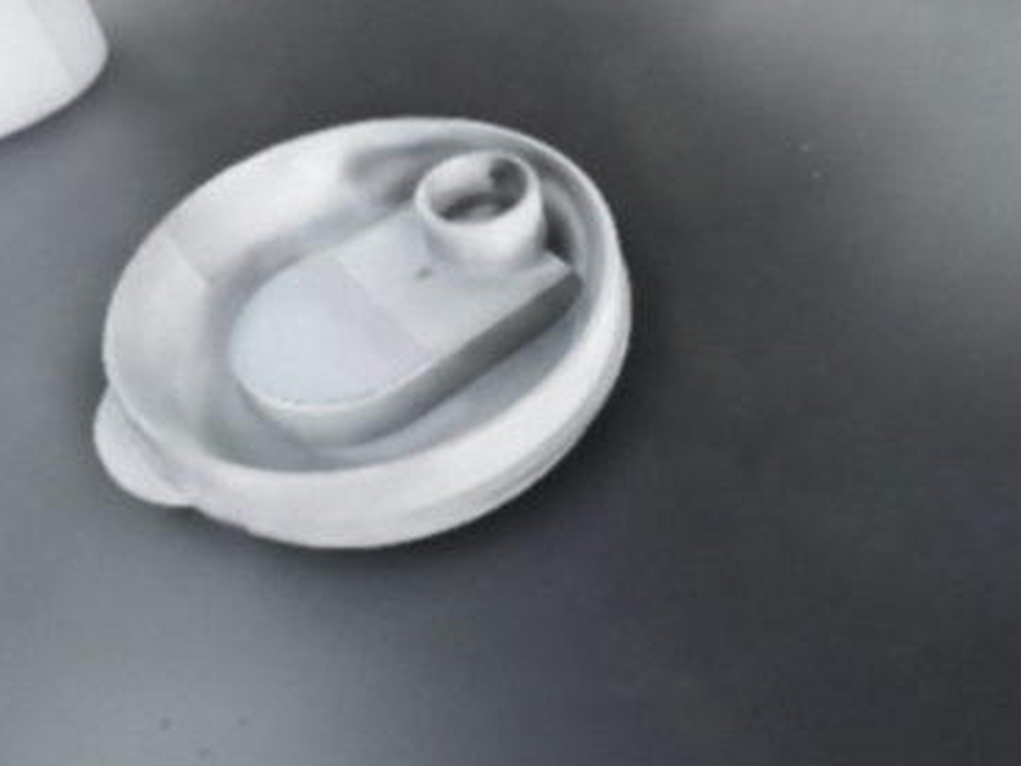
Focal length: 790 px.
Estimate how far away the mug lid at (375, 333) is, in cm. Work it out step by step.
Actual span ≈ 8.6 cm
Edge pixels: (105, 333), (628, 333)
Span in the image = 628 - 105 = 523 px
Depth = focal length · actual span / span in the image = 790 · 8.6 / 523 = 13.0 cm
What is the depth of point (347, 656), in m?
0.110
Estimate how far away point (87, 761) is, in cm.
10.5
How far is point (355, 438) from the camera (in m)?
0.130
